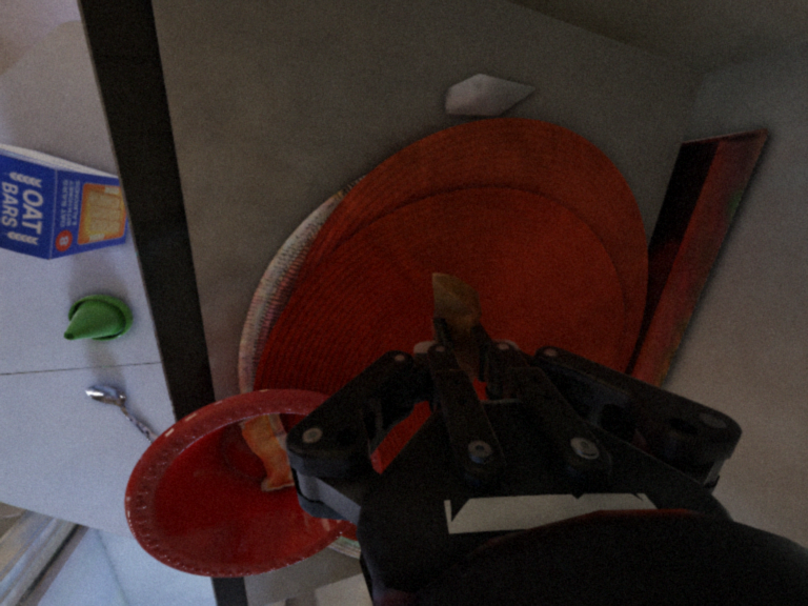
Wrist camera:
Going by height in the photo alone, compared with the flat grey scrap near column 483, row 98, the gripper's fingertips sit lower.
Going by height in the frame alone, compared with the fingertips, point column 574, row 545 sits lower.
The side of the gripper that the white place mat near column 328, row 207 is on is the left.
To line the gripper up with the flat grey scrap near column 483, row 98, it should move 3 cm to the right and 14 cm up.
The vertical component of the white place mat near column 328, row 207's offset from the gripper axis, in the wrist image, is 7 cm up.
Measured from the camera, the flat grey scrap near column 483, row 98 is 21 cm away.
